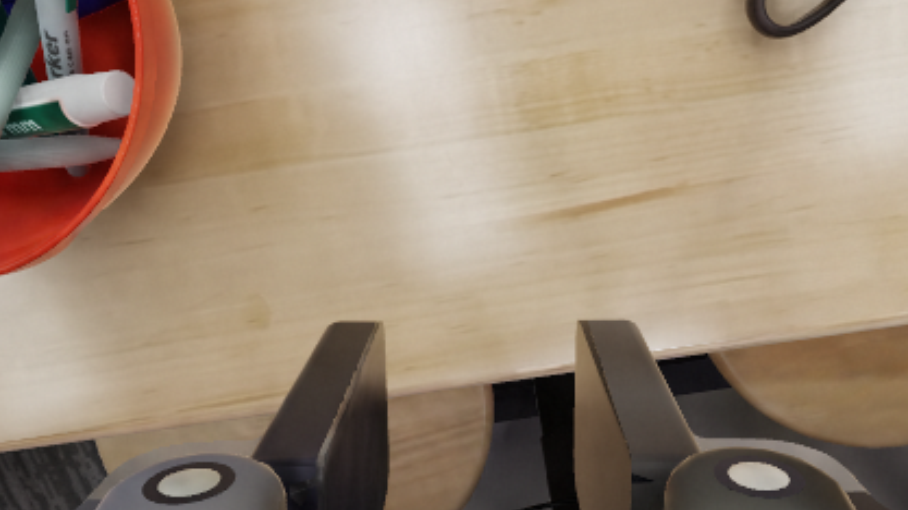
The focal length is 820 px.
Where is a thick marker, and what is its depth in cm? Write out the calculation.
Location: (35, 114)
Edge pixels: (62, 78), (71, 130)
Size in the image = √((71 − 62)² + (130 − 78)²) = 53 px
Real size ≈ 1.6 cm
Depth = focal length × real size ÷ size in the image = 820 × 1.6 ÷ 53 = 24.8 cm
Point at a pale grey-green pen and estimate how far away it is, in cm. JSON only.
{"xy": [3, 77], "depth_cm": 24.5}
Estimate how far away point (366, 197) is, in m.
0.313
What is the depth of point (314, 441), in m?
0.066
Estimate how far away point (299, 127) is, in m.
0.307
